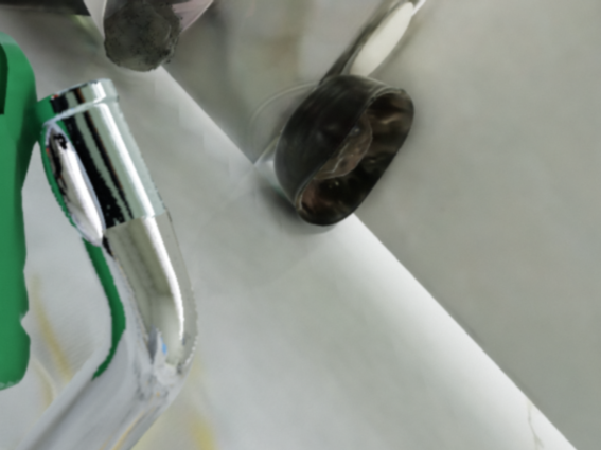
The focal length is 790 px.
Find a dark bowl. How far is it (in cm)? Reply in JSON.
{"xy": [357, 145], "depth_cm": 55.2}
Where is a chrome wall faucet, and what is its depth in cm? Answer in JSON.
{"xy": [136, 298], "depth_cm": 20.0}
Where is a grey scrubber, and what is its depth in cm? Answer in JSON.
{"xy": [128, 34], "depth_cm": 48.7}
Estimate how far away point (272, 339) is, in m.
0.443
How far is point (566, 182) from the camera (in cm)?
53.9
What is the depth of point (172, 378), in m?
0.208
